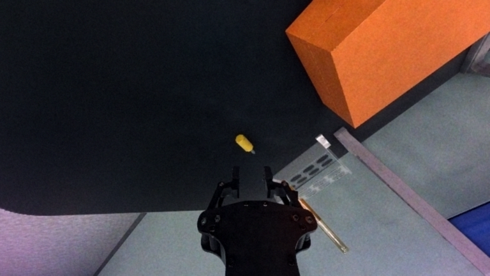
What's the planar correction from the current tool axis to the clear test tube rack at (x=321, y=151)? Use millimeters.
Right by 174 mm; down by 73 mm
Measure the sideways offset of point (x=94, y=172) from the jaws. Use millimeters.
Left by 197 mm
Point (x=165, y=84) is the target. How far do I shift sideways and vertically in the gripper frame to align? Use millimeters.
Left by 85 mm; up by 98 mm
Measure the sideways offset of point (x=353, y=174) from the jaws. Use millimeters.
Right by 313 mm
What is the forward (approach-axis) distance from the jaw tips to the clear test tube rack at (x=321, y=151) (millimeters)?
157 mm
